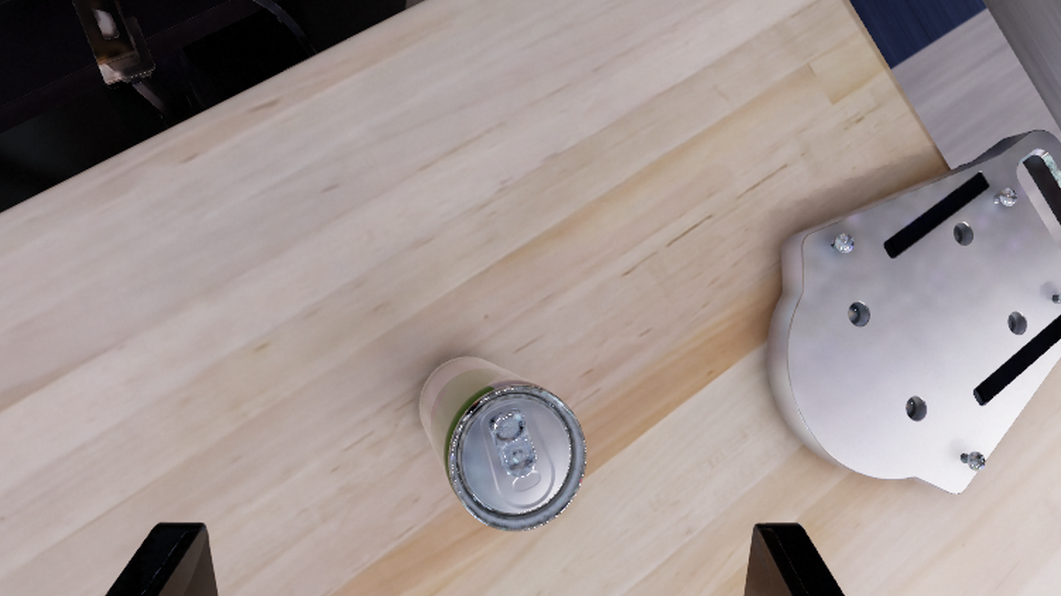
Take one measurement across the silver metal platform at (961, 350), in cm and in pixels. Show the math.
Real size ≈ 17.0 cm
Opposite edges: (890, 195), (1001, 437)
Size in the image = √((1001 - 890)² + (437 - 195)²) = 266 px
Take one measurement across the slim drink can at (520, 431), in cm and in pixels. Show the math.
Real size ≈ 5.2 cm
Opposite edges: (442, 467), (570, 409)
Size in the image = √((570 - 442)² + (467 - 409)²) = 141 px
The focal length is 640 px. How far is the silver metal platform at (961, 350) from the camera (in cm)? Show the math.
Depth = focal length · real size / size in the image = 640 · 17.0 / 266 = 40.9 cm
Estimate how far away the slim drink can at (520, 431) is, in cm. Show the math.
Depth = focal length · real size / size in the image = 640 · 5.2 / 141 = 23.6 cm
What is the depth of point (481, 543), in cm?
35.7
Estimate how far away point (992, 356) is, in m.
0.42
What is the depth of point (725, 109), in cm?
42.2
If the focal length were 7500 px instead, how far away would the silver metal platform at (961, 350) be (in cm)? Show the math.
Depth = focal length · real size / size in the image = 7500 · 17.0 / 266 = 479.3 cm
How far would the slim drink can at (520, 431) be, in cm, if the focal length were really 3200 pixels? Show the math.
Depth = focal length · real size / size in the image = 3200 · 5.2 / 141 = 118.0 cm
